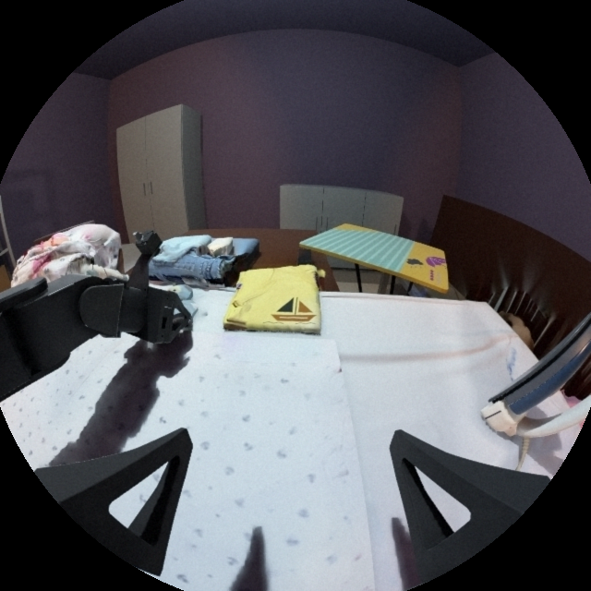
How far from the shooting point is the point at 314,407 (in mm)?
209

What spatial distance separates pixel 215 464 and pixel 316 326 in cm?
22.2

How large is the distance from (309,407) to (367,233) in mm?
771

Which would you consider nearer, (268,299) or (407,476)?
(407,476)

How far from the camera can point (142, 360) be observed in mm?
243

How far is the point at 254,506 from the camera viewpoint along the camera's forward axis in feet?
0.385

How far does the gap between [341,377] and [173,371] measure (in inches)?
8.30

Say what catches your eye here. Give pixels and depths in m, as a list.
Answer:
- folded denim jeans (223, 271): 0.412 m
- yellow folded garment (257, 297): 0.368 m
- cream block (214, 247): 0.457 m
- light blue cloth (173, 248): 0.412 m

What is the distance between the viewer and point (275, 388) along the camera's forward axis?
0.229 meters

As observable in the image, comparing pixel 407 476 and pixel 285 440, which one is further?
pixel 285 440

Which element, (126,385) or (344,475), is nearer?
(344,475)

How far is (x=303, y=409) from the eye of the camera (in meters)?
0.207

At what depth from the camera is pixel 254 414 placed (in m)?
0.200

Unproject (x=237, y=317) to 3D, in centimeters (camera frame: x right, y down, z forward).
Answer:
(-8.7, 3.3, 31.9)

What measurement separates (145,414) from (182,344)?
118 millimetres

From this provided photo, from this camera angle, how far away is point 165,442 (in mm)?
63

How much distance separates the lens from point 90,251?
353mm

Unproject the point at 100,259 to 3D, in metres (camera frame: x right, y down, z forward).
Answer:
(-0.522, -0.095, 0.411)
